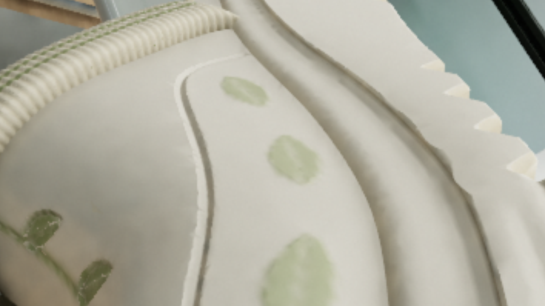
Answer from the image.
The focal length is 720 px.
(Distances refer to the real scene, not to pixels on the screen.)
The spot at (143, 68) and the spot at (479, 13): distance?
Answer: 1886mm
Say the depth of the spot at (91, 192).
Answer: 122mm
What's the depth to the spot at (299, 63)?
Answer: 151mm
What is the depth value of the spot at (143, 68)?
Answer: 160mm
The spot at (539, 6) is it farther from camera than the spot at (134, 197)? (yes/no)
Answer: Yes
What is the depth value of the spot at (479, 13)?
Answer: 1920mm
Where along the depth axis is the spot at (459, 56), counting from the camera?
Answer: 1948mm
